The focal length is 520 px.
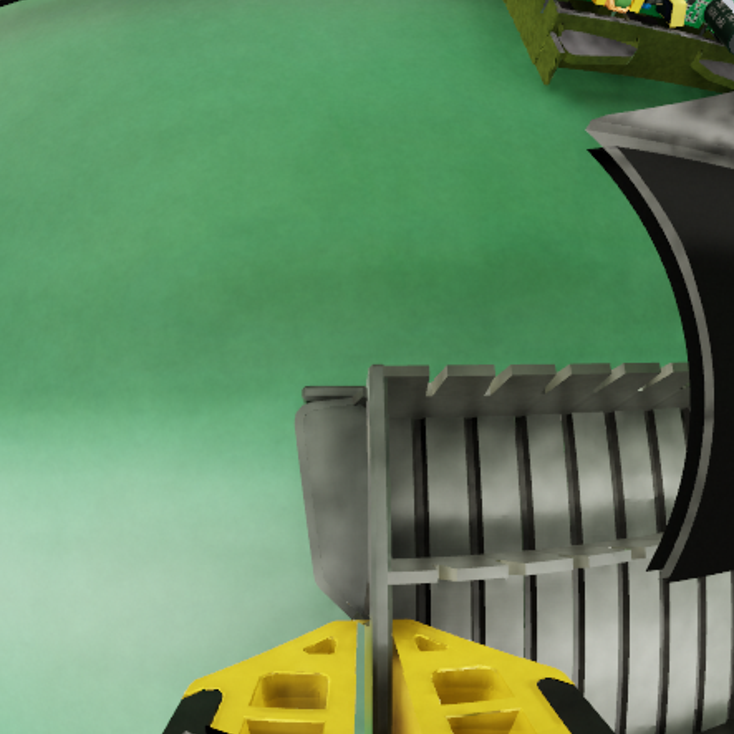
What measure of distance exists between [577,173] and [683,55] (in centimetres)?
10.6

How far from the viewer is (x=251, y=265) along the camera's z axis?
183 mm

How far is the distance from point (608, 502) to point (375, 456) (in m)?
0.068

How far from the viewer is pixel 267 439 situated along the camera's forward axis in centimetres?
16.8

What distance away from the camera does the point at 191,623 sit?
5.97 inches

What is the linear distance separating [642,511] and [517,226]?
11.9cm

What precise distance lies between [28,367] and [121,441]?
50mm

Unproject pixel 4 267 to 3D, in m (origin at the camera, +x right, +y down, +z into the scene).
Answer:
(-0.150, -0.041, 0.176)

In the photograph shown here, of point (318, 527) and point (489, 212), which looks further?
point (489, 212)

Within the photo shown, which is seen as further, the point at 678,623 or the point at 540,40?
the point at 540,40

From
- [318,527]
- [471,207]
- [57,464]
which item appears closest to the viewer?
[318,527]

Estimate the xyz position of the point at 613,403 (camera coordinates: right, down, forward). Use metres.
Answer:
(0.062, 0.009, 0.120)

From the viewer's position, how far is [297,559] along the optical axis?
16.0 centimetres

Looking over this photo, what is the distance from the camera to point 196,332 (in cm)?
17.5

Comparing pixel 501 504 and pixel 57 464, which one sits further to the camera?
pixel 57 464

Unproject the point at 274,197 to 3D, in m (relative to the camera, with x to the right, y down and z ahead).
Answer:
(-0.035, -0.065, 0.190)

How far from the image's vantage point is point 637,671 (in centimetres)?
10.5

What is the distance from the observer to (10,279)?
0.175m

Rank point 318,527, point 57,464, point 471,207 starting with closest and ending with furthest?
point 318,527 → point 57,464 → point 471,207

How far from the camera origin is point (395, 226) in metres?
0.190

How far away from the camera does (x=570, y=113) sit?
0.212 meters

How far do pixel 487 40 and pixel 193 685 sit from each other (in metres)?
0.275
